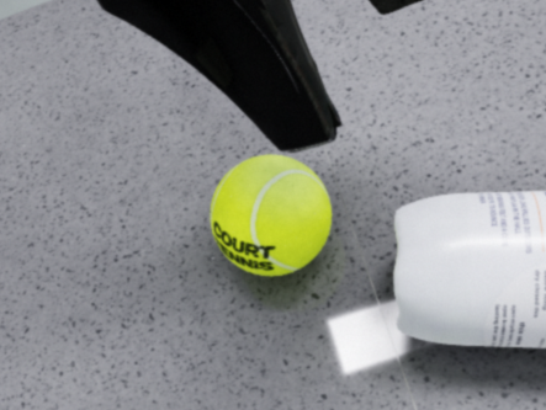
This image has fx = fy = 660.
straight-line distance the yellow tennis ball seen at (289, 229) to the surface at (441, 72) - 16.4 cm.
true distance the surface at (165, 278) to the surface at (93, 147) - 12.0 cm.
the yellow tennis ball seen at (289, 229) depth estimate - 33.3 cm.
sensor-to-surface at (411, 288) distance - 29.8 cm.
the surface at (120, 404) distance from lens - 36.8 cm.
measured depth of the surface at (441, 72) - 42.3 cm.
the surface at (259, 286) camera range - 38.3 cm.
